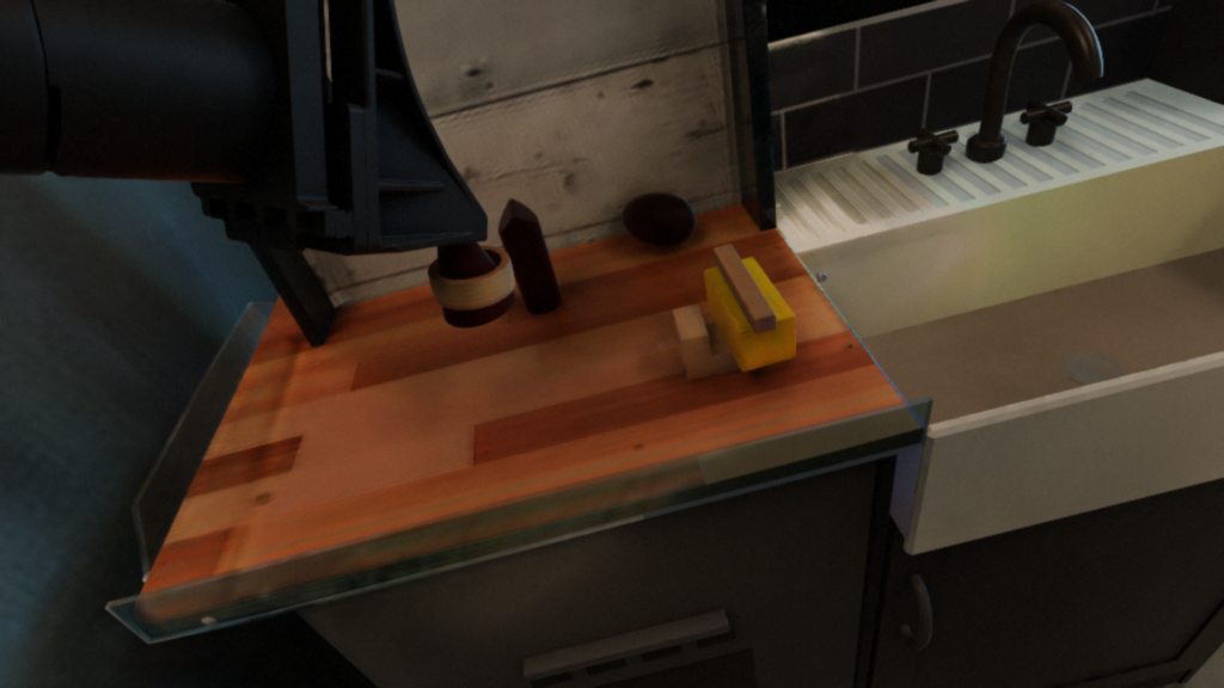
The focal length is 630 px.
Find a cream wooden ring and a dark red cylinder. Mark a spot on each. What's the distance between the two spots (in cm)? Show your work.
Cream wooden ring: pixel (451, 294), depth ≈ 29.9 cm
Dark red cylinder: pixel (537, 289), depth ≈ 41.6 cm
Offset in the image plane ≈ 3.0 cm
Depth offset = 41.6 − 29.9 = 11.7 cm
Distance = √(offset in the image plane² + depth offset²) = √(3.0² + 11.7²) = 12.1 cm
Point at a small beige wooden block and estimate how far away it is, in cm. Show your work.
Pixel: (697, 358)
Opposite edges: (695, 304), (713, 374)
Apparent size = √((713 − 695)² + (374 − 304)²) = 72 px
True size ≈ 4.0 cm
Distance = focal length × true size / apparent size = 630 × 4.0 / 72 = 35.0 cm
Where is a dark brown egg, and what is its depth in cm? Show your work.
Pixel: (649, 216)
Opposite edges: (621, 219), (695, 219)
Apparent size = 695 − 621 = 74 px
True size ≈ 5.5 cm
Distance = focal length × true size / apparent size = 630 × 5.5 / 74 = 46.8 cm
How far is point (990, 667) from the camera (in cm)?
54.0
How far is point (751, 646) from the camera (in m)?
0.448
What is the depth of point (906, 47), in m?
0.466
